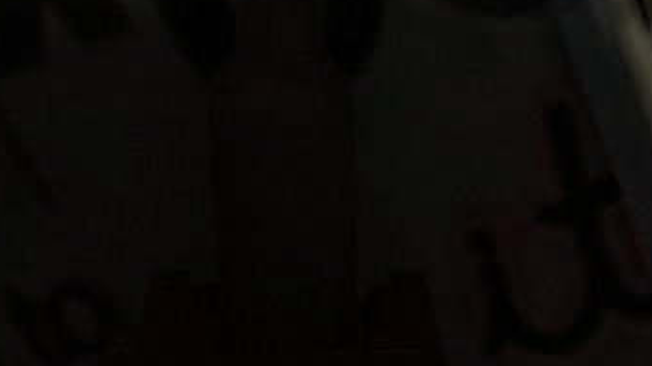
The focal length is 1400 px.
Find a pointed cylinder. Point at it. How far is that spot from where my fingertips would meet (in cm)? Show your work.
Where the fingertips would meet: pixel (289, 319), depth ~ 16.0 cm
Pointed cylinder: pixel (273, 301), depth ~ 14.6 cm
Ahead = object depth - fingertip depth = 14.6 - 16.0 = -1.4 cm
Right of the fingertips ~ -0.2 cm
Down from the fingertips ~ -0.3 cm
Straight-line distance = sqrt(ahead**2 + right**2 + down**2) = sqrt((-1.4)**2 + (-0.2)**2 + (-0.3)**2) = 1.4 cm
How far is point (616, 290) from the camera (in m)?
0.169
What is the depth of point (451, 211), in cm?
16.6
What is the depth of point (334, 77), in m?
0.140
